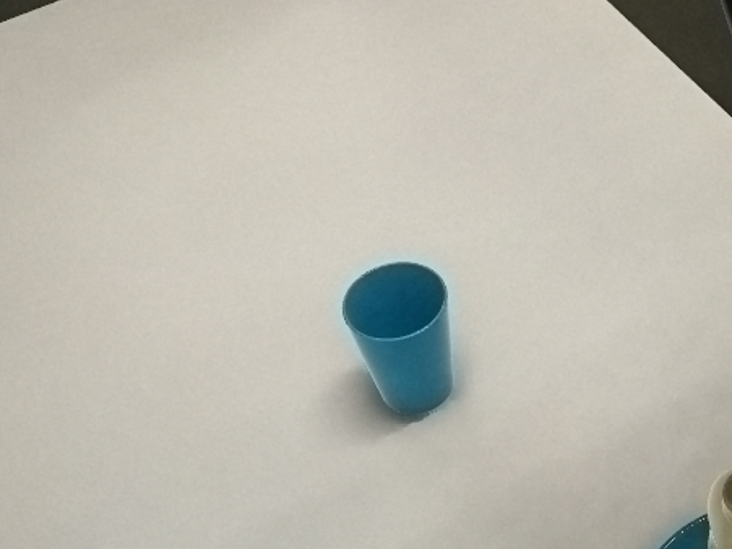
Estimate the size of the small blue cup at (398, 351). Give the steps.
Actual span: about 6.2 cm
Edge pixels: (391, 263), (404, 414)
Span in pixels = sqrt((404 - 391)^2 + (414 - 263)^2) = 152 px
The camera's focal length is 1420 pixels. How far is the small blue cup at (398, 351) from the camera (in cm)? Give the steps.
Depth = focal length * actual span / span in pixels = 1420 * 6.2 / 152 = 57.9 cm
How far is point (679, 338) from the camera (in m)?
0.594
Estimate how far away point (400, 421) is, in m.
0.577
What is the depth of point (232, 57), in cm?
75.3
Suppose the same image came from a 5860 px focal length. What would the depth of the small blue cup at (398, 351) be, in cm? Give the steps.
Depth = focal length * actual span / span in pixels = 5860 * 6.2 / 152 = 239.0 cm
